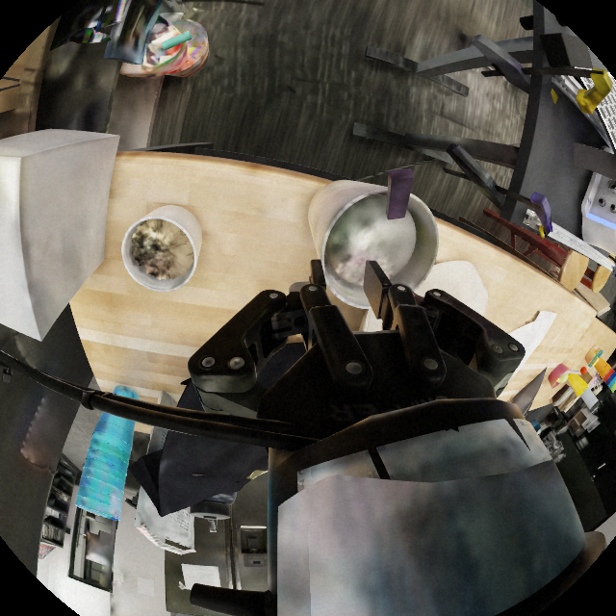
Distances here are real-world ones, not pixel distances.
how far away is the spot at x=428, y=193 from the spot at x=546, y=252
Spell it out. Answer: Seven hundred thirty-eight millimetres
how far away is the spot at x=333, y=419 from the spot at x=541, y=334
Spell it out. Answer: Seven hundred twenty-six millimetres
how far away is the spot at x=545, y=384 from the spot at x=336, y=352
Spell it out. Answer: One thousand three hundred fifteen millimetres
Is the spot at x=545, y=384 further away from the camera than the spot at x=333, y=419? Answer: Yes
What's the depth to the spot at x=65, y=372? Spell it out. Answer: Five hundred eighteen millimetres
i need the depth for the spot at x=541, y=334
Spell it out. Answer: Four hundred eighty-seven millimetres
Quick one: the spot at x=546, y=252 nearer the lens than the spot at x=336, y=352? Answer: No
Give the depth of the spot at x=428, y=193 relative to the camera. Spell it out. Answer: One thousand two hundred seventy-four millimetres
